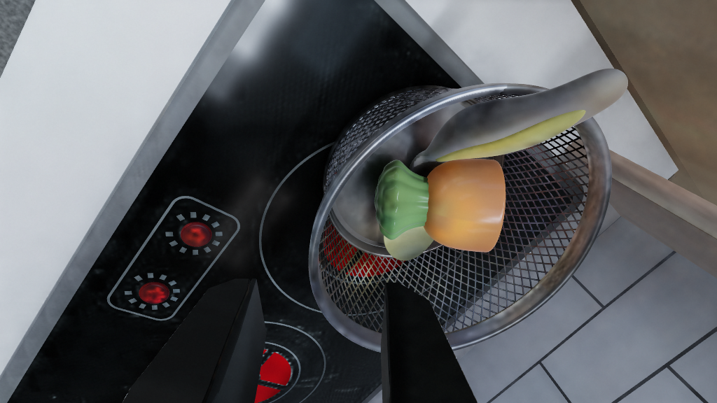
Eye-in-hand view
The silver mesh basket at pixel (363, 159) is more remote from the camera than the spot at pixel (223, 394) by three centimetres.
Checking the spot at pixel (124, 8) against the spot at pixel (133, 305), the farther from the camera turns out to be the spot at pixel (133, 305).
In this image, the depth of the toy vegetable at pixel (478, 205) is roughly thirteen centimetres.
